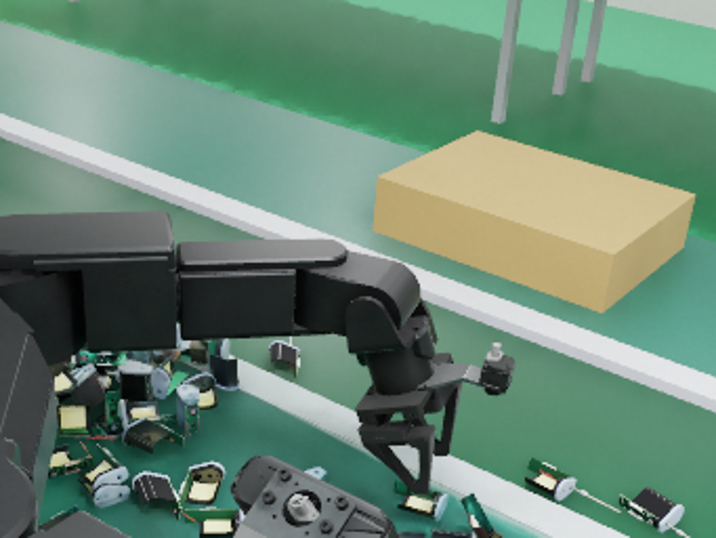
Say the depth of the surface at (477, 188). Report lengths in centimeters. 162
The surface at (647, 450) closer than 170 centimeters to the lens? yes
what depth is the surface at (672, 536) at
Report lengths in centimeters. 110
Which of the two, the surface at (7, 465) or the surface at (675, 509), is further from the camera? surface at (675, 509)
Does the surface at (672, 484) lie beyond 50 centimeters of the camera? yes
